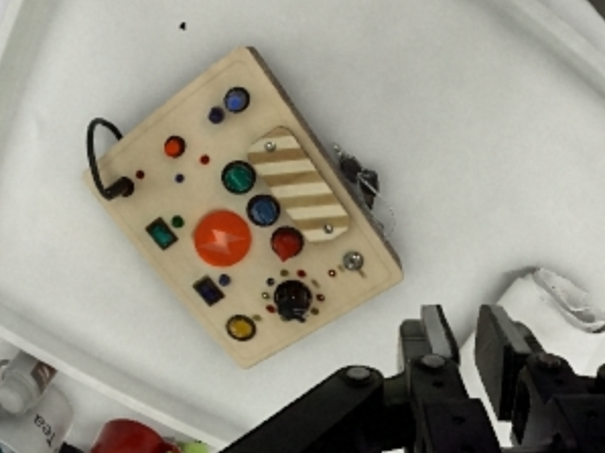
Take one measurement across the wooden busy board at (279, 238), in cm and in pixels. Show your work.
Physical size ≈ 19.4 cm
Opposite edges: (165, 101), (342, 314)
Size in the image = √((342 − 165)² + (314 − 101)²) = 277 px
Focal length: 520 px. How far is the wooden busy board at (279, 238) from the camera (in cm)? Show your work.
Depth = focal length × physical size / size in the image = 520 × 19.4 / 277 = 36.4 cm
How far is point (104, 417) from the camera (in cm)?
46.4
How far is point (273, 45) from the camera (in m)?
0.325
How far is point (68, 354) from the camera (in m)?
0.403
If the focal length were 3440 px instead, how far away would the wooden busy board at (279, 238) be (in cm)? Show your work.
Depth = focal length × physical size / size in the image = 3440 × 19.4 / 277 = 240.9 cm
